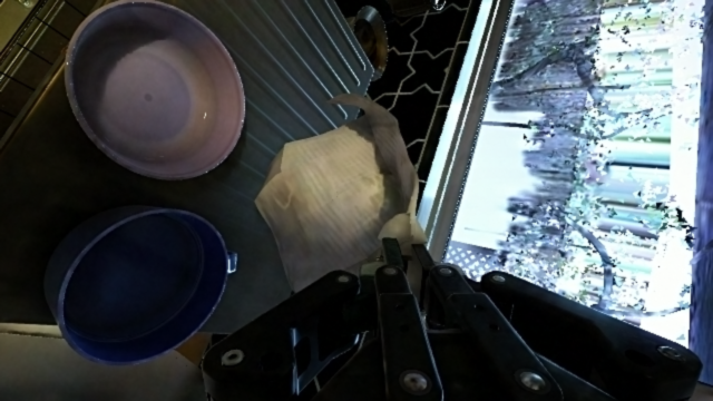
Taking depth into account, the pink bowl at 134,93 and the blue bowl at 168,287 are 151 millimetres apart.
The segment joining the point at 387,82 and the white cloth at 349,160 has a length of 469 millimetres.
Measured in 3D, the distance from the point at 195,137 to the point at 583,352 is 289 millimetres.
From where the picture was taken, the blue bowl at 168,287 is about 257 millimetres away.
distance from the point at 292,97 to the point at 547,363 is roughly 350 millimetres
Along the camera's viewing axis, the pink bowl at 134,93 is 233 millimetres out.
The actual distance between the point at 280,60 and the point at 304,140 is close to 97 millimetres.
